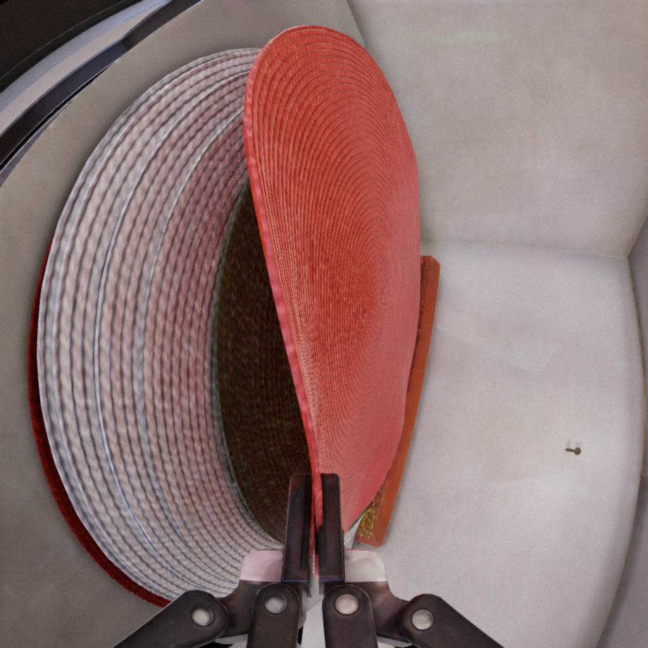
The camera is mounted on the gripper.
Should the hand be moved left or right to match up with the round place mat near (76, 197)?
Left

How far is the round place mat near (76, 197) in front of your fingers, counting only the gripper's forward direction?
0.019 m

